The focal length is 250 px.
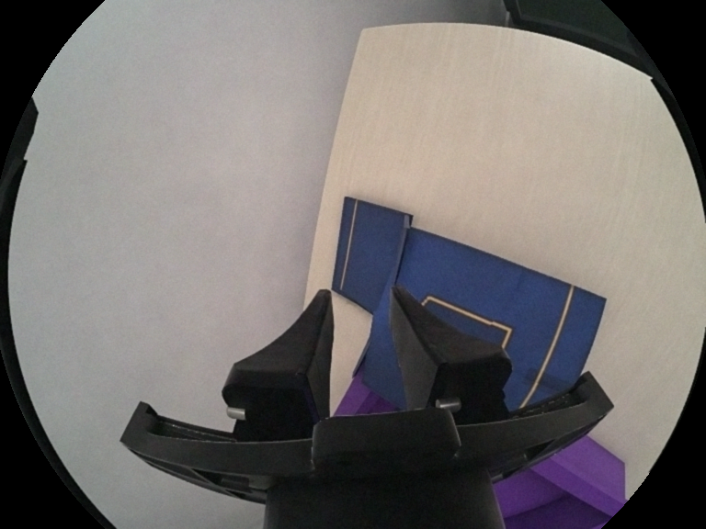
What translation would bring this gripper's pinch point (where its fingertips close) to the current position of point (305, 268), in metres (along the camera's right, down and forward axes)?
(-0.074, -0.013, 0.239)

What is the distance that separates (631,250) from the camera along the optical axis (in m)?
0.108

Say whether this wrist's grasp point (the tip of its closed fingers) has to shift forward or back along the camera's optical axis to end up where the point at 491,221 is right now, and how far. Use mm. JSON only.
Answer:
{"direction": "forward", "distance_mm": 66}

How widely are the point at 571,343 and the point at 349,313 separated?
0.262 meters

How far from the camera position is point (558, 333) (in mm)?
118

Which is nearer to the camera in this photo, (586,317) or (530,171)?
(586,317)

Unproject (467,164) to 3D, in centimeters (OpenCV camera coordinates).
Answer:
(10.1, -8.8, 19.3)

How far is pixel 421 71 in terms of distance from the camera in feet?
0.631

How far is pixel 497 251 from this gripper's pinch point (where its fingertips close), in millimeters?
142

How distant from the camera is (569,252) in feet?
0.488

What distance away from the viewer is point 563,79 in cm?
11.1

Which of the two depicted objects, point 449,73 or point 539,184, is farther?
point 449,73

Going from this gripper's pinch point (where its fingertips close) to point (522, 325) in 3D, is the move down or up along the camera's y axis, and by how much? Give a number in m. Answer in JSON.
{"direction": "down", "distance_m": 0.020}

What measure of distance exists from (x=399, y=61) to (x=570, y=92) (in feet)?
0.572

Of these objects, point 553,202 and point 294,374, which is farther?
point 553,202

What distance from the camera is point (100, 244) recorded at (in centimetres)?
13.7

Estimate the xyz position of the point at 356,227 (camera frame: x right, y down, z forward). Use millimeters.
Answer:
(4, -41, 274)

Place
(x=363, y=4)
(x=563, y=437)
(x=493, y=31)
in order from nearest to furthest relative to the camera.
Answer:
(x=563, y=437) < (x=493, y=31) < (x=363, y=4)

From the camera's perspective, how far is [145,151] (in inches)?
5.54

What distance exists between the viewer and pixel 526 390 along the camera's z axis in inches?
4.71

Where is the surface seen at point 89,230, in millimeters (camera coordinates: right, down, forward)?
(-221, -28, 125)

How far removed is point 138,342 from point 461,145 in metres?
0.388

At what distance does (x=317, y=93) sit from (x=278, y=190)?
0.123 m

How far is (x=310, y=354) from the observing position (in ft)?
0.220

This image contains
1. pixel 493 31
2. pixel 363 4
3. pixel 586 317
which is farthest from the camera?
pixel 363 4

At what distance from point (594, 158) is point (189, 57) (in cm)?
33.5

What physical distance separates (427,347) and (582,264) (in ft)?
0.596
